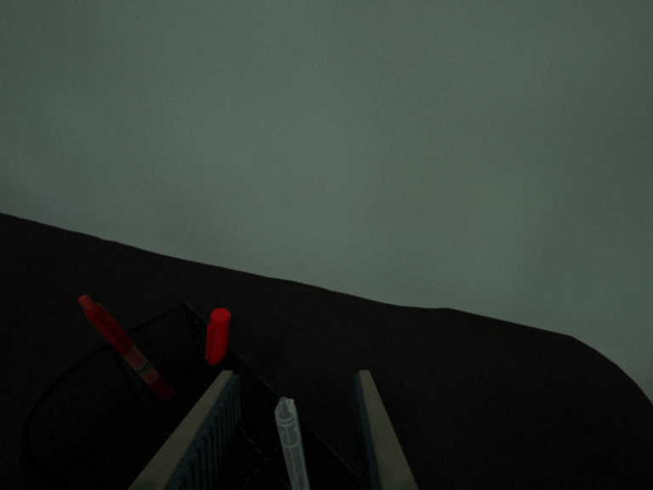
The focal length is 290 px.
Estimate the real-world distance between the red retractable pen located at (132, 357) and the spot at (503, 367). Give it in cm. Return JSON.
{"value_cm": 37.6}
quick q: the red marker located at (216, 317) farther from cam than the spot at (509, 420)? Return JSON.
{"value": false}
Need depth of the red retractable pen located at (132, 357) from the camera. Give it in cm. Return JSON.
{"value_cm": 22.3}
